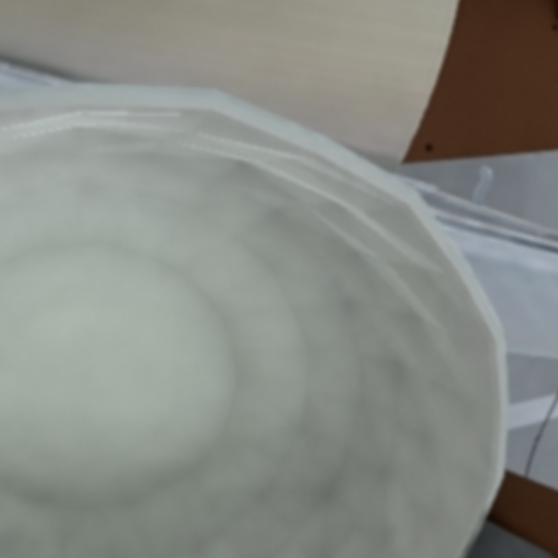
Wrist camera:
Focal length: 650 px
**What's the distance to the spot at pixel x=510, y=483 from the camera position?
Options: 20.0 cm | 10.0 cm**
10.0 cm

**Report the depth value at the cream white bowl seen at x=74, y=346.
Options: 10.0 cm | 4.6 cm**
10.0 cm

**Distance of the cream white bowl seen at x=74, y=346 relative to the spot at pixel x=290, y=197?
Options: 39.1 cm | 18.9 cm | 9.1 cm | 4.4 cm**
4.4 cm

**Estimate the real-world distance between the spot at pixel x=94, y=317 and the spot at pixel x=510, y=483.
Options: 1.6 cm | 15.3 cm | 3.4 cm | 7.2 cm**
7.2 cm

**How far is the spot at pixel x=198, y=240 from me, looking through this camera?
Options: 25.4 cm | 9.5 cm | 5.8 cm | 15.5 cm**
9.5 cm

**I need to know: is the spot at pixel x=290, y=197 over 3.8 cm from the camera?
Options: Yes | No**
Yes

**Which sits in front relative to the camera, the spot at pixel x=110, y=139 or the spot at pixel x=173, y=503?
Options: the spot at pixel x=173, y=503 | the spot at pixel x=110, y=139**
the spot at pixel x=110, y=139

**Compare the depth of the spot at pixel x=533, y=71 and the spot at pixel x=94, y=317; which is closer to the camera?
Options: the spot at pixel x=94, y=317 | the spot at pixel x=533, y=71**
the spot at pixel x=94, y=317

